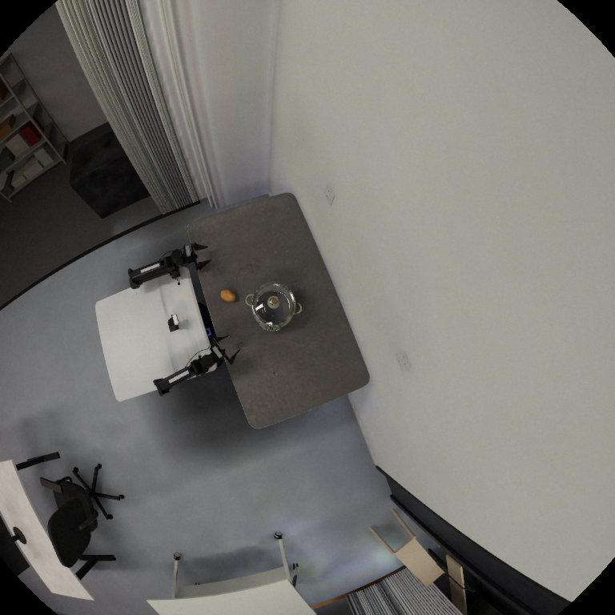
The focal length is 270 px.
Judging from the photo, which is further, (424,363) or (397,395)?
(397,395)

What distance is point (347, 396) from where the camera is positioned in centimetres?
228.3

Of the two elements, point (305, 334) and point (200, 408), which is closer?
point (305, 334)

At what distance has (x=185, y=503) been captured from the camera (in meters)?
1.87

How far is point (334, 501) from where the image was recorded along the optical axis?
2.05 meters

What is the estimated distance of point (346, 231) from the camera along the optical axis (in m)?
1.24

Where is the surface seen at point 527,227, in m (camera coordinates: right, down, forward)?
(0.433, -0.157, 0.399)

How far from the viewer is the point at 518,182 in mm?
377

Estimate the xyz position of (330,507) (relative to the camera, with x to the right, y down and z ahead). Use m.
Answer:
(0.210, 1.835, 2.035)

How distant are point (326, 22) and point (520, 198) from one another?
3.066ft

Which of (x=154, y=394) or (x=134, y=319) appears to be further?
(x=154, y=394)

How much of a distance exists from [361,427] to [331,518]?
0.98 meters

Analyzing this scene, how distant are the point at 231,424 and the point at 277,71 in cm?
260.2

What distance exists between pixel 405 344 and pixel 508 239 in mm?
675

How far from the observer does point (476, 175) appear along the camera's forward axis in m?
0.47

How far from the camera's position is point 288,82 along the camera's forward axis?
1130 mm

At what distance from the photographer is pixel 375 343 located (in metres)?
1.37
